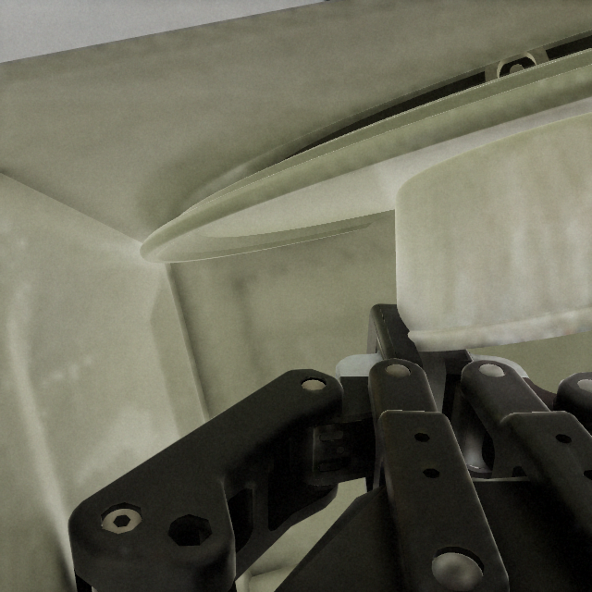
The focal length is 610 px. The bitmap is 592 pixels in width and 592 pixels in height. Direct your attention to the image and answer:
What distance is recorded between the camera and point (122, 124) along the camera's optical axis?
0.279 feet

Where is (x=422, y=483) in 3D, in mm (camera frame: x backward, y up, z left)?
(-87, -27, -18)

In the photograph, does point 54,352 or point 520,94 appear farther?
point 54,352

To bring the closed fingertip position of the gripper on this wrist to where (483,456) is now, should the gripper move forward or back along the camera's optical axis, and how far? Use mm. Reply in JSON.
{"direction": "back", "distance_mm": 45}

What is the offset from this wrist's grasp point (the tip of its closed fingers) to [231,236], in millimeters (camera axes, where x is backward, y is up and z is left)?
(-95, 38, 58)

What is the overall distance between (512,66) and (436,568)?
0.320ft

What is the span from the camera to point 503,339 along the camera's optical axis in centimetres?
12.4

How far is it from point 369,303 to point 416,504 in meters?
0.300

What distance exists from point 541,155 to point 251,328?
26.4cm

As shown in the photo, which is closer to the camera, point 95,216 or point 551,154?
point 551,154

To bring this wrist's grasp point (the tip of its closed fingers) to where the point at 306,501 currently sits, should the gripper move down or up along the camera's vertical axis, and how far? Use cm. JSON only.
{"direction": "down", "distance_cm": 3.0}

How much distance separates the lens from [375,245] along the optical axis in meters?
0.378

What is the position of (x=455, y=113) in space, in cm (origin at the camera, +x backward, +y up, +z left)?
(-9.4, 2.8, -2.5)

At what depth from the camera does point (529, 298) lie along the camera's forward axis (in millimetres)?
123

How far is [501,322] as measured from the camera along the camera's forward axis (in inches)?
4.91

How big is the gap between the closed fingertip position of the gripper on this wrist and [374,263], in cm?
21.1

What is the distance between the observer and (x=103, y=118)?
0.265 feet

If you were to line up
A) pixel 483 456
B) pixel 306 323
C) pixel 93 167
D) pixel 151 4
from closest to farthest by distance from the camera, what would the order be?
pixel 151 4
pixel 93 167
pixel 483 456
pixel 306 323

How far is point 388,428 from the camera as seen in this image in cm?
10.0

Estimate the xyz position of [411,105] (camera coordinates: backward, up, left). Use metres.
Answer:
(-0.141, 0.044, -0.027)

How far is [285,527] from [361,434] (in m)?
0.023

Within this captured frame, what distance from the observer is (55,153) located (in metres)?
0.091

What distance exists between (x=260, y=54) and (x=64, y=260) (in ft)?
0.232

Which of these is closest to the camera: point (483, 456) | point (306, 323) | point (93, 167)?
point (93, 167)

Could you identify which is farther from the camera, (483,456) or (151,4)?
(483,456)

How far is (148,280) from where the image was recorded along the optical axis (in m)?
0.258

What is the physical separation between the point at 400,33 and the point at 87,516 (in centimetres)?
7.6
